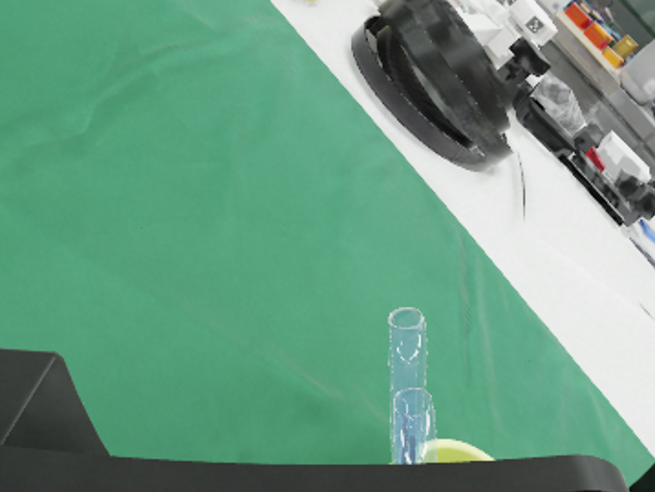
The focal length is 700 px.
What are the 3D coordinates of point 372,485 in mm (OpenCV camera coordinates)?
(2, 13, 38)

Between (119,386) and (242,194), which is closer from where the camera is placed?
(119,386)

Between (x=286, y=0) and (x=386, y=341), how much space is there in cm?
43.1

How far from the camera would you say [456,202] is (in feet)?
2.220

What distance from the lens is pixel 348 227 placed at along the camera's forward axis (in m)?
0.474

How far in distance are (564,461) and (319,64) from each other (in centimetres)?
59.1

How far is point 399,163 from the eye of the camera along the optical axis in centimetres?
58.6

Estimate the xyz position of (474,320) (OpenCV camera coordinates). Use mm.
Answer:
(107, 56, 502)

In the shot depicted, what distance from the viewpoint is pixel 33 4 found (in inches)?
15.51

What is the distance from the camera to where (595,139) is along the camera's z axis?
1074 mm

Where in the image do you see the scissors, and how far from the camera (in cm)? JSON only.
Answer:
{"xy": [403, 410], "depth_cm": 15.4}

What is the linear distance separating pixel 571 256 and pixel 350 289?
17.83 inches

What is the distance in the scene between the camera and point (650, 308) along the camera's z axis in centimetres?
88.1

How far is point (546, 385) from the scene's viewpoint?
0.521 m

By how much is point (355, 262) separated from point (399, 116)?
289 mm

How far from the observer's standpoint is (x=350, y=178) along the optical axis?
513mm

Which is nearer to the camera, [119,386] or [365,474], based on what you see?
[365,474]

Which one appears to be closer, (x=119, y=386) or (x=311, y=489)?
(x=311, y=489)
